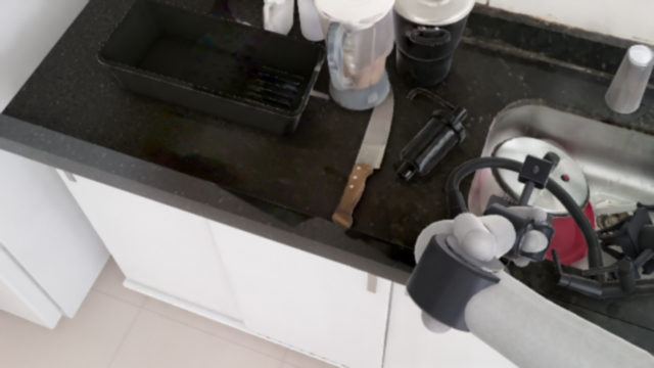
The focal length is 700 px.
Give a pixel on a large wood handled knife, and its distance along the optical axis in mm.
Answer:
(366, 163), 1245 mm

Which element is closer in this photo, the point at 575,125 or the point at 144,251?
the point at 575,125

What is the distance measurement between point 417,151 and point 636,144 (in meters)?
0.45

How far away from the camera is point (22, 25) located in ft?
4.92

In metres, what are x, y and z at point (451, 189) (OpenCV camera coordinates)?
(0.206, 0.009, 1.170)

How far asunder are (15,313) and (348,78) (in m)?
1.30

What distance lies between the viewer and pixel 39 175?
67.37 inches

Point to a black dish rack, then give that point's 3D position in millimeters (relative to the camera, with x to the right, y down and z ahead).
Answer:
(250, 59), at (-150, -244, 1385)

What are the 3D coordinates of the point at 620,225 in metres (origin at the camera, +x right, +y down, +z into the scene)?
(0.523, 0.074, 1.255)

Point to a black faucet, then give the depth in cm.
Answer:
(622, 284), 105.6 cm

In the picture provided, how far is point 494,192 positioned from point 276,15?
0.55 metres

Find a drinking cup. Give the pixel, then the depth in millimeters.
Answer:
(626, 81), 1235 millimeters

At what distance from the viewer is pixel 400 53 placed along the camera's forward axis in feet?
4.29

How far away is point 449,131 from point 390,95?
16.5 cm

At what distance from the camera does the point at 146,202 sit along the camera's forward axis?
1500 millimetres

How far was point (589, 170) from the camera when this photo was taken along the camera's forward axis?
140.9cm

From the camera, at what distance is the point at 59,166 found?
1.30 metres

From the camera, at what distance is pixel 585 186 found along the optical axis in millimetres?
1315

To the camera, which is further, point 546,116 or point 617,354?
point 546,116

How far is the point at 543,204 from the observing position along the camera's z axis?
1252 mm

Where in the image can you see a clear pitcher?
[363, 87]

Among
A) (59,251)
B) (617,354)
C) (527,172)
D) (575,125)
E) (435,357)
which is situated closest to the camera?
(617,354)
